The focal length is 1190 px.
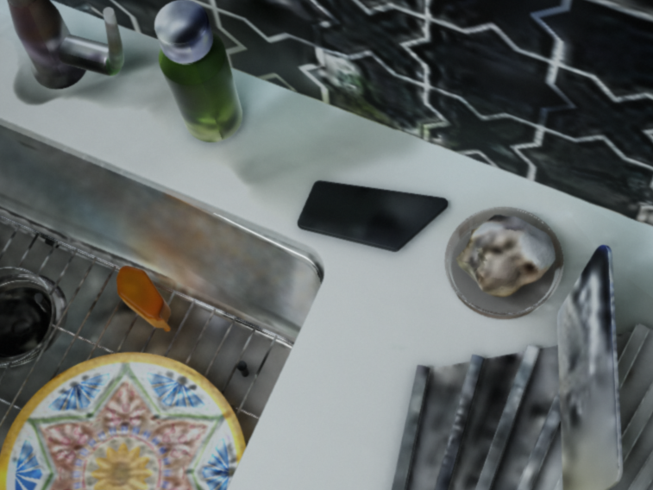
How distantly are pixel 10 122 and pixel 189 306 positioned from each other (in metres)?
0.307

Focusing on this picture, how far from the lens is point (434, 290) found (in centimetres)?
110.0

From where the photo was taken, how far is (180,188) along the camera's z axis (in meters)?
1.160

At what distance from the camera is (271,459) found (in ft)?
3.444

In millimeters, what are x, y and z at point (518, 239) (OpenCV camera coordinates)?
(169, -5, 1046)

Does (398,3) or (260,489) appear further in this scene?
(260,489)

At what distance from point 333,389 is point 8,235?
0.547 meters

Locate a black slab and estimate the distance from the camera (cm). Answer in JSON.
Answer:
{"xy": [361, 211], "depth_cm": 112.8}

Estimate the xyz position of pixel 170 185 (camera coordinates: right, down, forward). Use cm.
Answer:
(-15.3, -5.8, 116.2)

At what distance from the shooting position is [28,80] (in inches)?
48.03

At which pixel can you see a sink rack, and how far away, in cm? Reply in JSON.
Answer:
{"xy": [53, 242], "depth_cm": 138.5}

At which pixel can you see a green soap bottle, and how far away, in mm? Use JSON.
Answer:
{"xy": [202, 99], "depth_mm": 1098}

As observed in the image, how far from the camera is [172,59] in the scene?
41.45 inches

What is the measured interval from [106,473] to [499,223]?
511 millimetres

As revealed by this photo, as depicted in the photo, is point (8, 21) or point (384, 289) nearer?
point (384, 289)

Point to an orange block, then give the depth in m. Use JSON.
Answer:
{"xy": [138, 298], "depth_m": 1.299}

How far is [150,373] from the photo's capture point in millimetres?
1302

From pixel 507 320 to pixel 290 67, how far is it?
1.050ft

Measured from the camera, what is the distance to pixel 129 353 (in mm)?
1310

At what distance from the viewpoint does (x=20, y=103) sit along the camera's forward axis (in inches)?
47.63

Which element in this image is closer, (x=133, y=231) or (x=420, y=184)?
(x=420, y=184)
